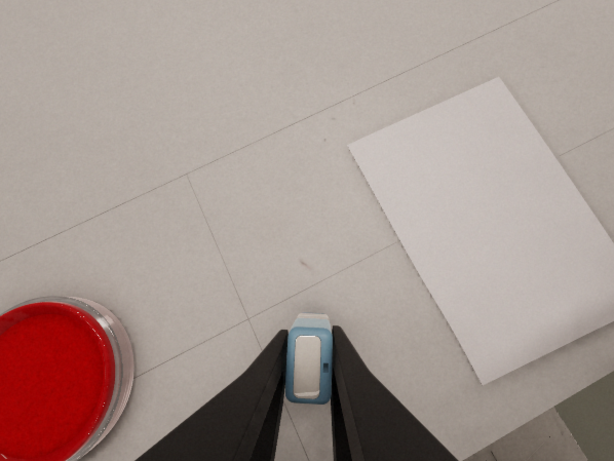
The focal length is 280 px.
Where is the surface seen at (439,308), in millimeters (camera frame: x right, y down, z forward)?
(69, 40, 142)

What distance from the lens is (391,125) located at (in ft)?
0.55

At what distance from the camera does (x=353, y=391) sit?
62 mm

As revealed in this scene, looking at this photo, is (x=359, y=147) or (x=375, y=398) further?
(x=359, y=147)

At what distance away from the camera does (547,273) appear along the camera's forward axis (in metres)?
0.14

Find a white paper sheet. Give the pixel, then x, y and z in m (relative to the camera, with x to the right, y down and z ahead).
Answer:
(469, 240), at (0.088, 0.006, 0.149)

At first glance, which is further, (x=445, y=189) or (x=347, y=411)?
(x=445, y=189)

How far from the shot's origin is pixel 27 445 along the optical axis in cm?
12.6

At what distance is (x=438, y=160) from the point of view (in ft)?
0.53

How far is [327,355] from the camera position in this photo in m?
0.08

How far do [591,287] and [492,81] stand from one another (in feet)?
0.42

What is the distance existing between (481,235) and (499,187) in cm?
3.1

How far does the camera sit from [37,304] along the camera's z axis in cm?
13.6

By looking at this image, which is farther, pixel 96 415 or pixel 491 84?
pixel 491 84

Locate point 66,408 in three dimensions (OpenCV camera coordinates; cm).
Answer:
(-11.2, 8.2, 12.9)

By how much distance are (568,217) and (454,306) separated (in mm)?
81

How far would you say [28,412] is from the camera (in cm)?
12.9

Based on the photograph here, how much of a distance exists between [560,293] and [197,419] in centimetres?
17.5
